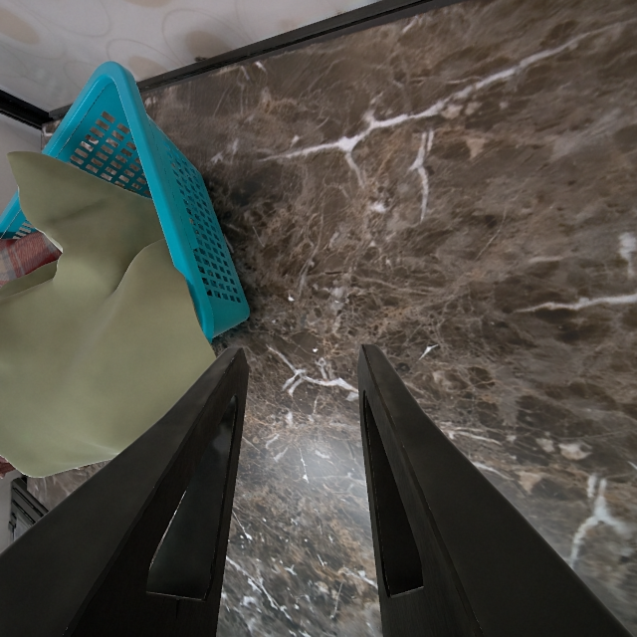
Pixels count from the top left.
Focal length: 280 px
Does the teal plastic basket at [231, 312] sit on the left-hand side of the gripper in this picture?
yep
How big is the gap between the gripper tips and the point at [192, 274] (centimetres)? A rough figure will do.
14
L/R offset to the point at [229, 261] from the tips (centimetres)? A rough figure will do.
left by 9
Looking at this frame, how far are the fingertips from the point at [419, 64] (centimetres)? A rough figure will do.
27
